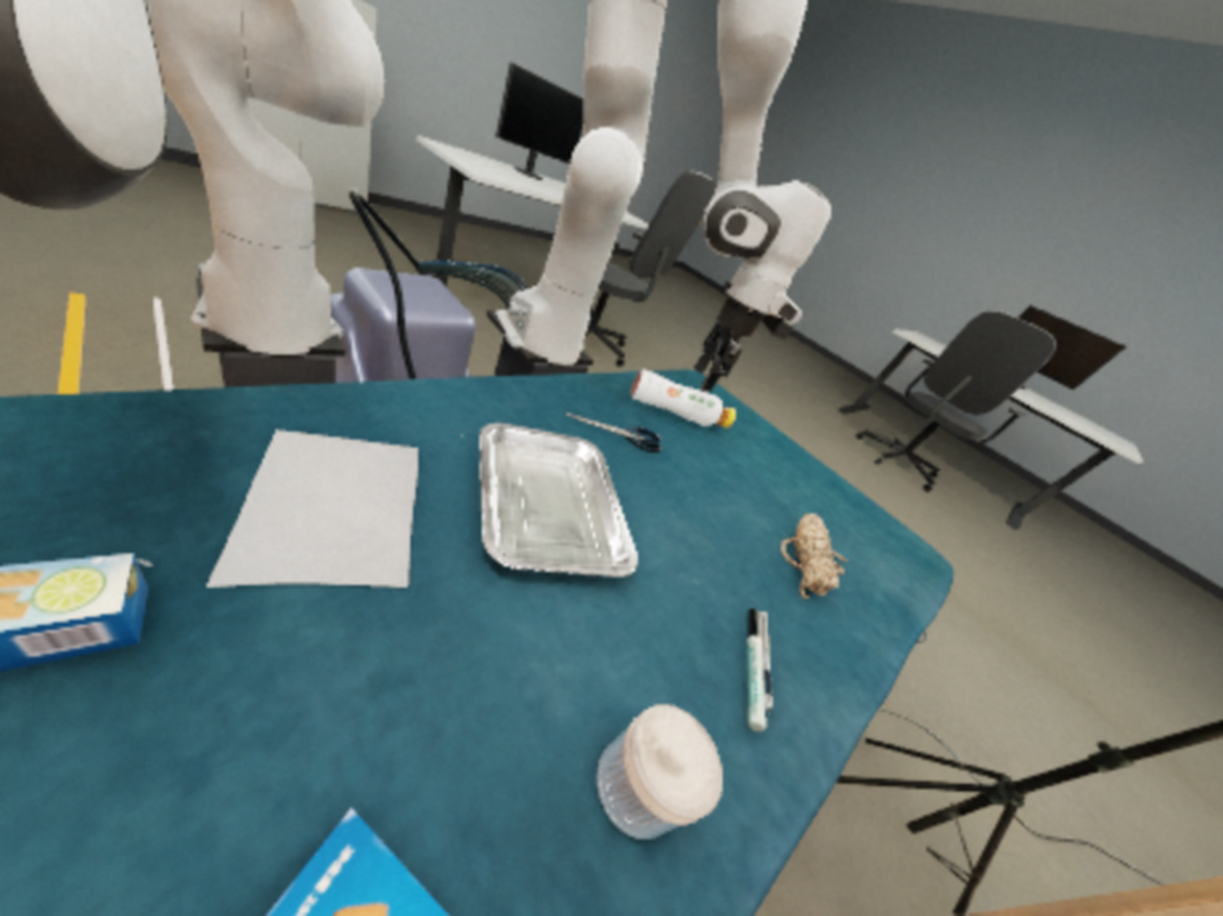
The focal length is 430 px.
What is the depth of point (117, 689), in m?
0.293
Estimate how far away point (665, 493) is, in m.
0.685
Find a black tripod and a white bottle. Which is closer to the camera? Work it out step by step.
Black tripod: pixel (1107, 758), depth ≈ 78.2 cm
White bottle: pixel (708, 403), depth ≈ 87.7 cm
Depths: 78.2 < 87.7
Closer: black tripod
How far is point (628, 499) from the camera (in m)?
0.642
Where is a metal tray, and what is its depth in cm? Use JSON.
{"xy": [578, 530], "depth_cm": 55.3}
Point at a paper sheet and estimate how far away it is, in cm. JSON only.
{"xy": [292, 506], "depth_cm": 43.9}
